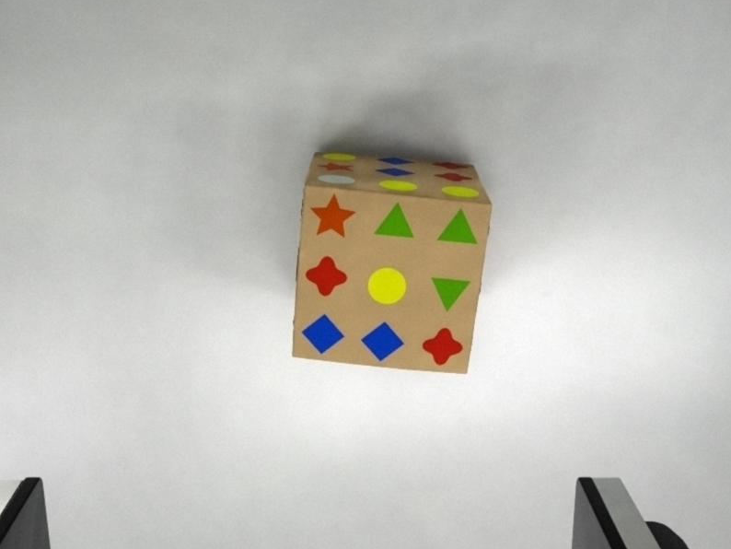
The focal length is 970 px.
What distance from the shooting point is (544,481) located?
0.360 metres

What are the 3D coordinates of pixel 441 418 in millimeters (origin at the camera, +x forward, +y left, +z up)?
(353, -28, -53)

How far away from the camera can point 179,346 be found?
0.347 m

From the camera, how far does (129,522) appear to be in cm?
37.0

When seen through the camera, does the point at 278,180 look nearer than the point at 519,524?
Yes

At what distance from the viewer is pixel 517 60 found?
0.314 meters

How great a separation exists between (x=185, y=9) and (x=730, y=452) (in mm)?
247

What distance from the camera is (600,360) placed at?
345 millimetres

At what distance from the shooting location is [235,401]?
353mm

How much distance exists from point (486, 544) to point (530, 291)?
0.103m

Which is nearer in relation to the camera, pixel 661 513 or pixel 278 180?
pixel 278 180

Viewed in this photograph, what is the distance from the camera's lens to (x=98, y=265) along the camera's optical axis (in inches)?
13.31

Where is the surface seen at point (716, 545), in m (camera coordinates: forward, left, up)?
(0.366, -0.133, -0.103)

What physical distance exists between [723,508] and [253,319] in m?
0.188

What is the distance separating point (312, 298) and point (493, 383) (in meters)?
0.096

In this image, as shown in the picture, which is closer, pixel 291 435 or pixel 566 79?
pixel 566 79

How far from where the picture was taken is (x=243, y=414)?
1.162ft

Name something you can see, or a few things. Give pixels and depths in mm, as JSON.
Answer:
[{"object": "patterned cube", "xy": [415, 273], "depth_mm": 280}]
